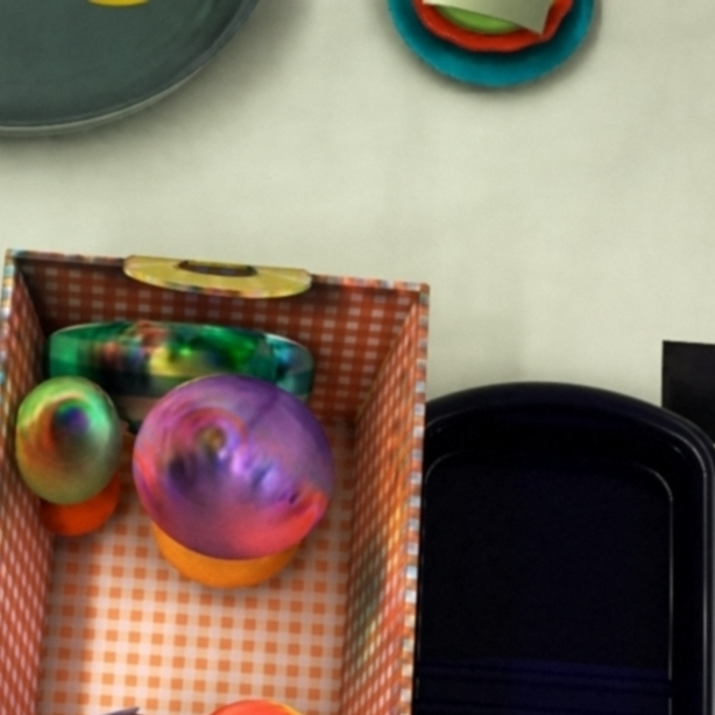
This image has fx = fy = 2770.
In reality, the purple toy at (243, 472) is 3.2 inches wide.
